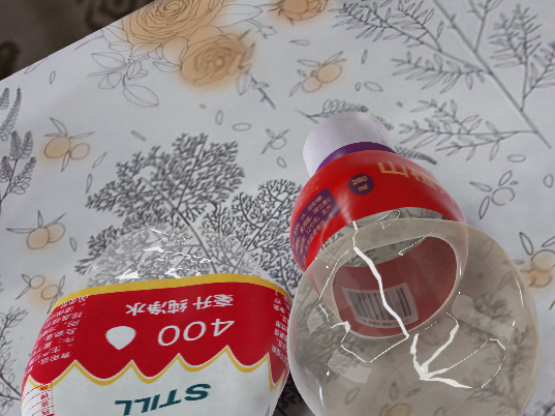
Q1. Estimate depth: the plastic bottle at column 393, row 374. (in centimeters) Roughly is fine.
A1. 77

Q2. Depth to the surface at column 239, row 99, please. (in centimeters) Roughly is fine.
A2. 97

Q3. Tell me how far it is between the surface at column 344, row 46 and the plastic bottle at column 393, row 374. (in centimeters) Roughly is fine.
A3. 23

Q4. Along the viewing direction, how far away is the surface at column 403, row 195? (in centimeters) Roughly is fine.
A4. 83

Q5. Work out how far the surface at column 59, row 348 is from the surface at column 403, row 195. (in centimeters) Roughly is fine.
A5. 12

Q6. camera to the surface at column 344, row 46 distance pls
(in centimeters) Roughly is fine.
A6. 97

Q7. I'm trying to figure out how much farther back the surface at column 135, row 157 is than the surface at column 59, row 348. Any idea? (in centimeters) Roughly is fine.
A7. 13

